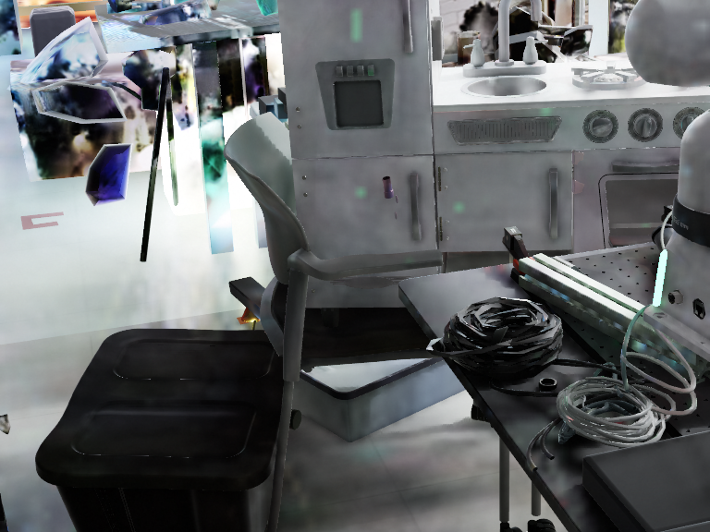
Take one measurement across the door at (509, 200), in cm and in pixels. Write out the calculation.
Actual span ≈ 23.7 cm
Opposite edges: (437, 202), (572, 199)
Apparent span = √((572 - 437)² + (202 - 199)²) = 135 px
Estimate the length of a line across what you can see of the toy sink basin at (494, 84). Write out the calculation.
Actual span ≈ 16.4 cm
Opposite edges: (461, 86), (552, 86)
Apparent span = 552 - 461 = 91 px
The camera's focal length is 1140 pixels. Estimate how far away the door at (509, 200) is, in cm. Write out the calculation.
Depth = focal length · actual span / apparent span = 1140 · 23.7 / 135 = 200.1 cm
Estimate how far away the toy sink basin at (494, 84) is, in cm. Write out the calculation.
Depth = focal length · actual span / apparent span = 1140 · 16.4 / 91 = 205.5 cm
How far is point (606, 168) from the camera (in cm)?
198.6
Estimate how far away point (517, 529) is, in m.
2.236
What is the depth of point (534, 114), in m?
1.967
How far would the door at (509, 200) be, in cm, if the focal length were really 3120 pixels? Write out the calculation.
Depth = focal length · actual span / apparent span = 3120 · 23.7 / 135 = 547.7 cm
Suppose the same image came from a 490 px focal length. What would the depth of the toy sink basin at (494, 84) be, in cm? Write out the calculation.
Depth = focal length · actual span / apparent span = 490 · 16.4 / 91 = 88.3 cm
